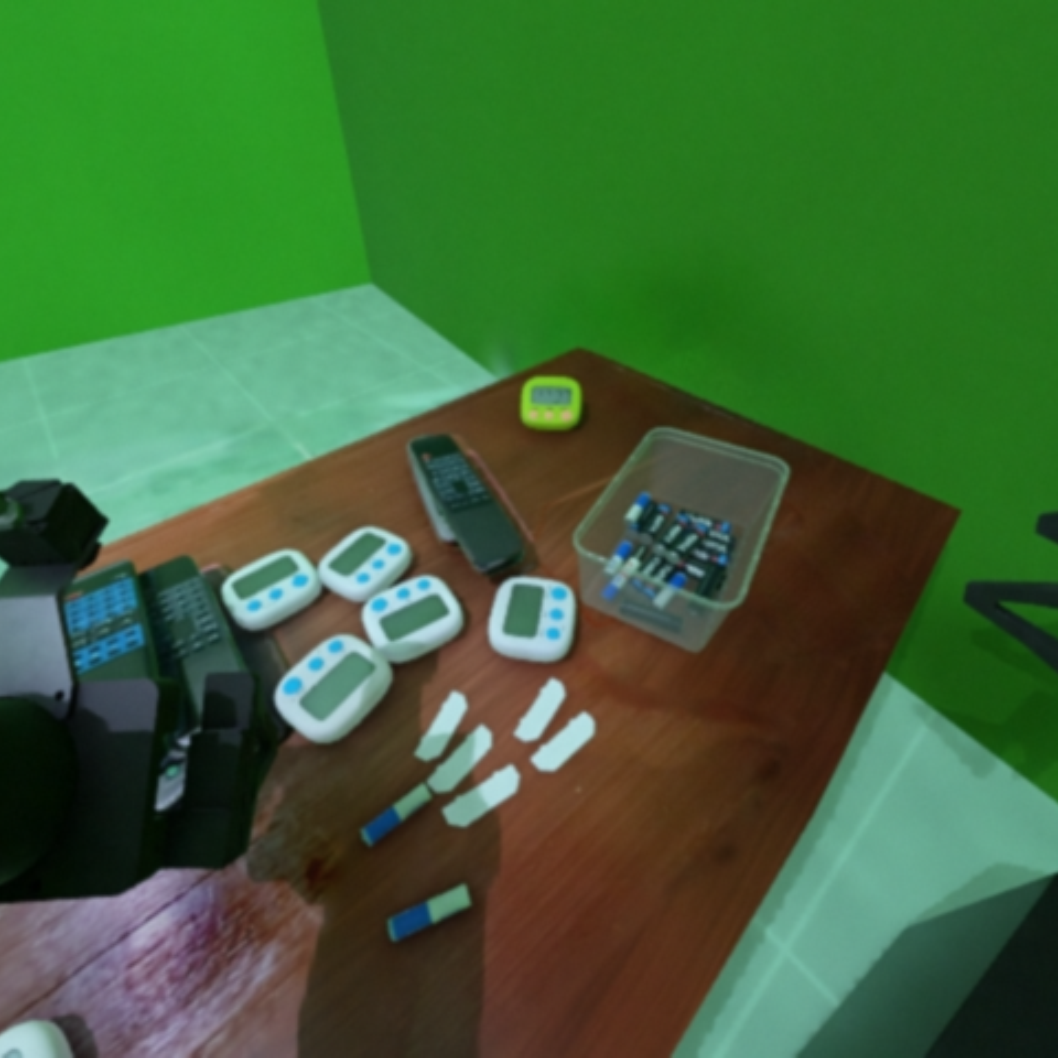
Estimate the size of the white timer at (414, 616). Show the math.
Real size ≈ 7.3 cm
Edge pixels: (370, 638), (454, 597)
Size in the image = √((454 − 370)² + (638 − 597)²) = 93 px
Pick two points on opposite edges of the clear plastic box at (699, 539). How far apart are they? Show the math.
Real size ≈ 12.9 cm
Edge pixels: (602, 496), (755, 564)
Size in the image = √((755 − 602)² + (564 − 496)²) = 167 px
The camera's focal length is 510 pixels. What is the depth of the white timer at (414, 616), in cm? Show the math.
Distance = focal length × real size / size in the image = 510 × 7.3 / 93 = 40.0 cm
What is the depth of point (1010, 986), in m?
0.311
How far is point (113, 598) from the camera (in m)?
0.384
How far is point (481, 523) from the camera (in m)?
0.459
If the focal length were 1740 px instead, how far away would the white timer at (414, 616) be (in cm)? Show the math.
Distance = focal length × real size / size in the image = 1740 × 7.3 / 93 = 136.6 cm
